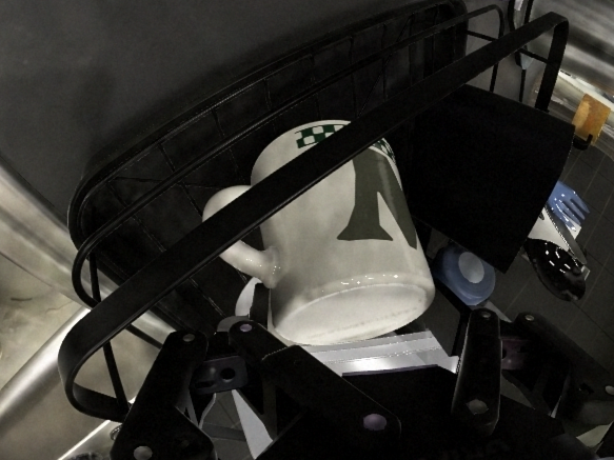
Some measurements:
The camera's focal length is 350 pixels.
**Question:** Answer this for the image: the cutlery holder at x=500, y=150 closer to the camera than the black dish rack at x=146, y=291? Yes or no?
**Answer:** no

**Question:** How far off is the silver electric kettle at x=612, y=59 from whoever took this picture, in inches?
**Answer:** 10.4 inches

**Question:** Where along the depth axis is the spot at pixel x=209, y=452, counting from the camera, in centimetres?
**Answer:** 6.0 centimetres

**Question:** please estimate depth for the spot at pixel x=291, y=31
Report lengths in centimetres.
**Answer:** 18.8 centimetres

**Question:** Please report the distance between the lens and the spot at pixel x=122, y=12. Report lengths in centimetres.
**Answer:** 12.2 centimetres

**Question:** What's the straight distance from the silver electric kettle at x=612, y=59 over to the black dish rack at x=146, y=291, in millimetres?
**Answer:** 499 millimetres

